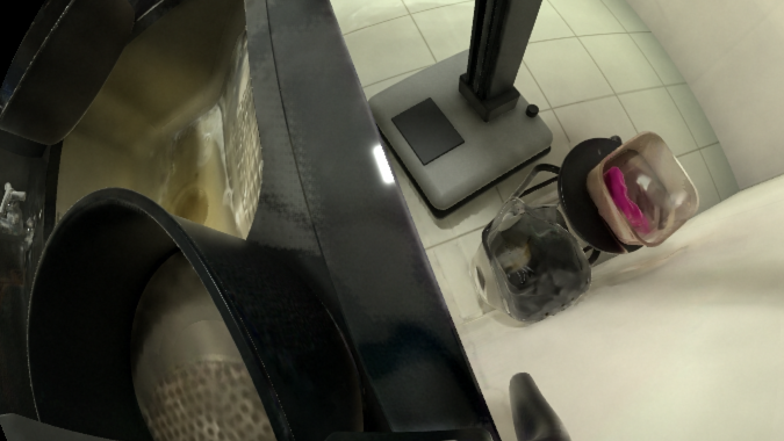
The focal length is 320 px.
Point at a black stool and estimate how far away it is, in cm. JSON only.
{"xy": [575, 174], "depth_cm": 68.9}
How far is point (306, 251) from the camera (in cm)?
15.7
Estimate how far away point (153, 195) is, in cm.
35.7
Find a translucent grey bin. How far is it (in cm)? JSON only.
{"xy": [540, 281], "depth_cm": 74.2}
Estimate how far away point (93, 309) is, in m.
0.113
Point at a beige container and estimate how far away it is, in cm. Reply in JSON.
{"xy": [663, 209], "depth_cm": 66.0}
